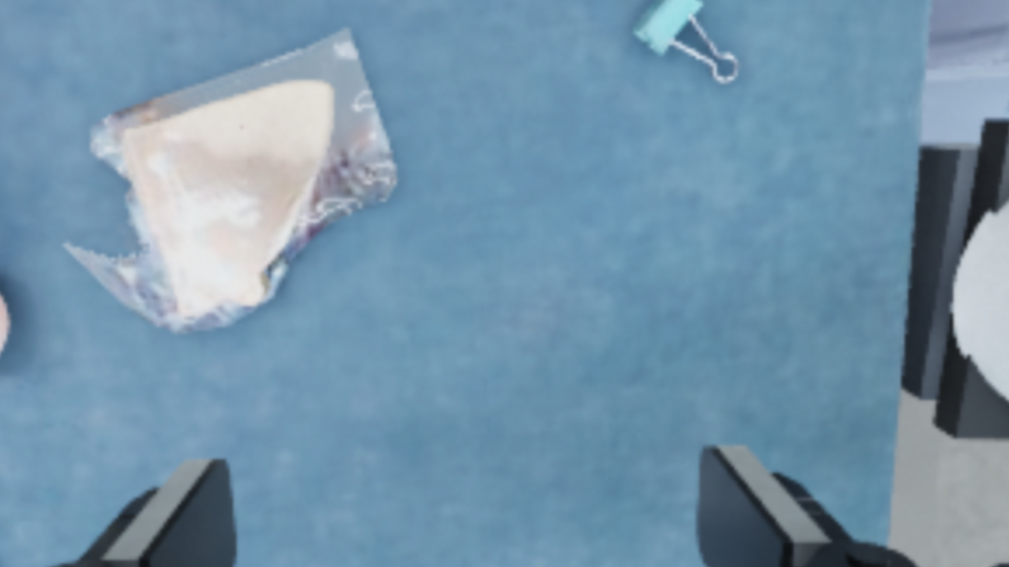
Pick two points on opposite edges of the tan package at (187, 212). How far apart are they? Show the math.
Actual size ~ 18.2 cm
Endpoints: (73, 254), (389, 140)
Size in the image = sqrt((389 - 73)**2 + (254 - 140)**2) = 336 px
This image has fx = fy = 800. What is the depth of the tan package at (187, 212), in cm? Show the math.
Depth = focal length * actual size / size in the image = 800 * 18.2 / 336 = 43.3 cm
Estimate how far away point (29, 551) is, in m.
0.480
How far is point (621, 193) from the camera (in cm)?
42.7
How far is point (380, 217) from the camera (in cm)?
43.1
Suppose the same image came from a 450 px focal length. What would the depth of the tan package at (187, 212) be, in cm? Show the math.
Depth = focal length * actual size / size in the image = 450 * 18.2 / 336 = 24.4 cm
